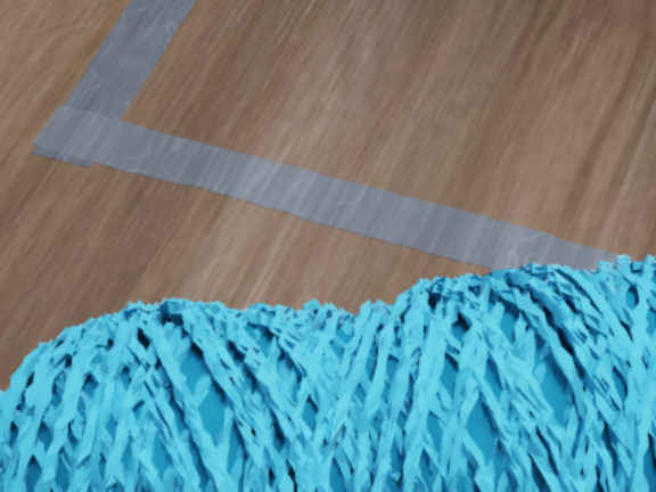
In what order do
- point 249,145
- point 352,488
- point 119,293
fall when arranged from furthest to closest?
1. point 249,145
2. point 119,293
3. point 352,488

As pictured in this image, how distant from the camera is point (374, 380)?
1.683 feet

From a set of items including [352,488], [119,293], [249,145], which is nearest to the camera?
[352,488]

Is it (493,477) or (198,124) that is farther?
(198,124)

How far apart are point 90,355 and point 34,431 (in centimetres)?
2.6

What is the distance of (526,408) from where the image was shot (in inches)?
19.79

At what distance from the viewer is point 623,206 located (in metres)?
0.681

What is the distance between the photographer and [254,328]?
53.5 cm

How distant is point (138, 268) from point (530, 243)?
0.443ft

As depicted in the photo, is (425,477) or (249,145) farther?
(249,145)

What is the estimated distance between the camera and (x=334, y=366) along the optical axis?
0.516 metres

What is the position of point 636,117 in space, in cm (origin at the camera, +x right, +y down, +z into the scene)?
(11.3, -4.7, 71.2)

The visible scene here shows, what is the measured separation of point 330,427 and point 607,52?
0.925ft

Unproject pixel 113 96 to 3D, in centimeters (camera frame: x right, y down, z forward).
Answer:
(-8.0, -5.6, 72.6)

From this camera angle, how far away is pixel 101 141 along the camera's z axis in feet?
2.328

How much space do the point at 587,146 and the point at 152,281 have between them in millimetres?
166

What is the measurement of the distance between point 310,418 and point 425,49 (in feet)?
0.868

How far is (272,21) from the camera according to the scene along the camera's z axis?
0.754 m

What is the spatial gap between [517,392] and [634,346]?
33 millimetres

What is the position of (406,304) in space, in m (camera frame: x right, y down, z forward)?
(0.022, 0.016, 0.536)

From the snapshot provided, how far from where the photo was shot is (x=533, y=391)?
50.3cm

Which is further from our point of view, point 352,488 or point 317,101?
point 317,101

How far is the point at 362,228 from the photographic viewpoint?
2.220 ft
